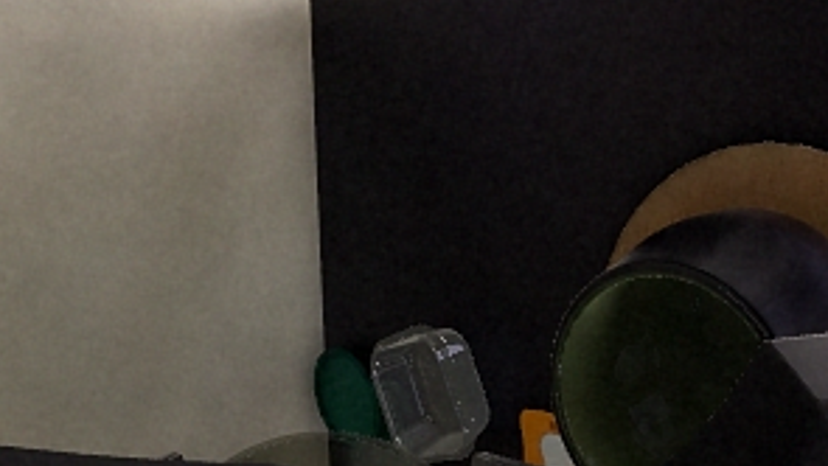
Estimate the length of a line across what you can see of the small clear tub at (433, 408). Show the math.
Physical size: about 8.8 cm
Opposite edges: (408, 328), (452, 459)
Size in the image = sqrt((452 - 408)^2 + (459 - 328)^2) = 138 px
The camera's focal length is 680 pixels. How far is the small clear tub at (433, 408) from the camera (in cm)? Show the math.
Depth = focal length * physical size / size in the image = 680 * 8.8 / 138 = 43.4 cm
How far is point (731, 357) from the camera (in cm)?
25.2
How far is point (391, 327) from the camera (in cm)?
49.1
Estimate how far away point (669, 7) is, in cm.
27.5
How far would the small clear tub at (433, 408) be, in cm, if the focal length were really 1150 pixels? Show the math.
Depth = focal length * physical size / size in the image = 1150 * 8.8 / 138 = 73.3 cm
